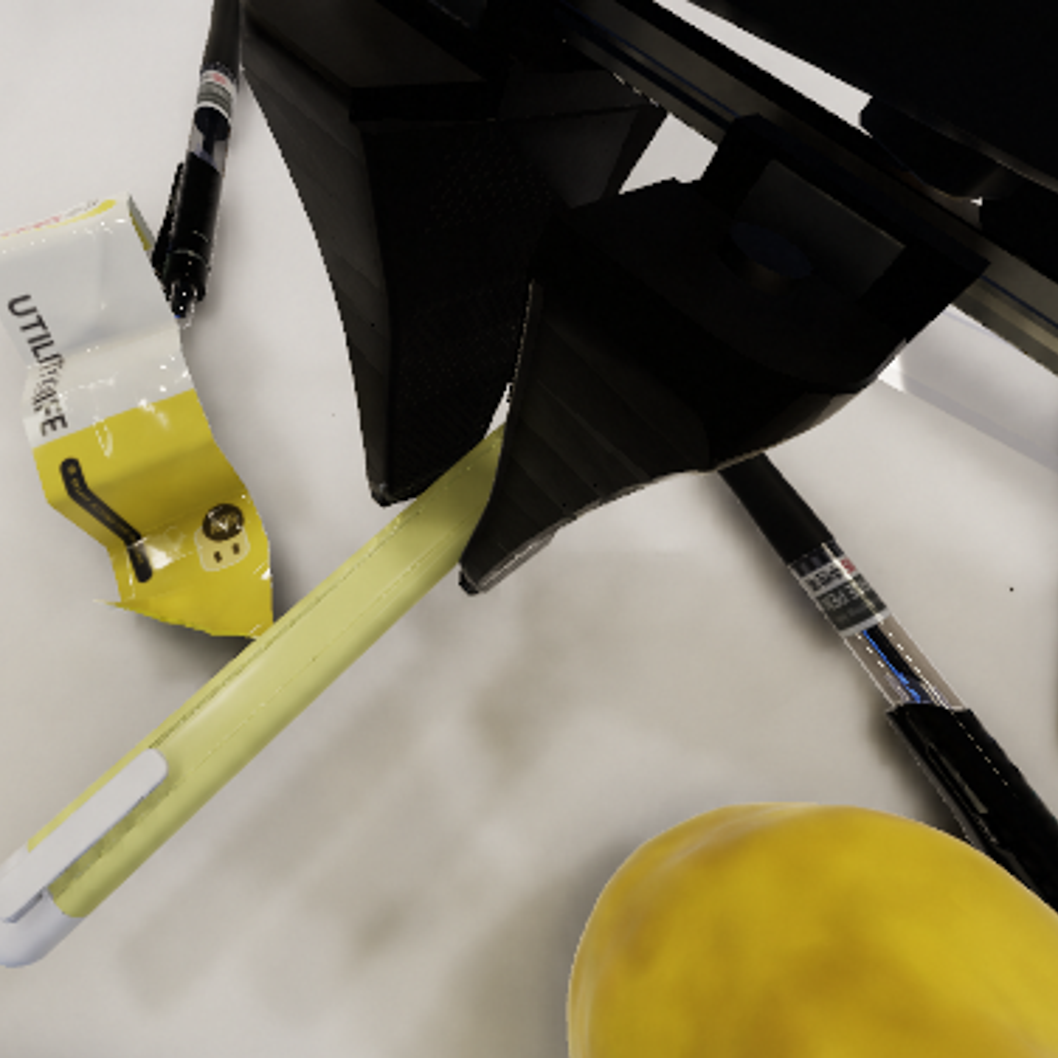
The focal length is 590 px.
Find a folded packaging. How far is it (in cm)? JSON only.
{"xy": [119, 386], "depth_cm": 13.2}
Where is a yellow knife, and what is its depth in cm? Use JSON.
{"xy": [125, 794], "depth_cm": 8.9}
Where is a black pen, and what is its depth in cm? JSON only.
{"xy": [195, 189], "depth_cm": 17.0}
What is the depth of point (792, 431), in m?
0.044
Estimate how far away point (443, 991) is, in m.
0.118
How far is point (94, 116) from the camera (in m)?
0.198
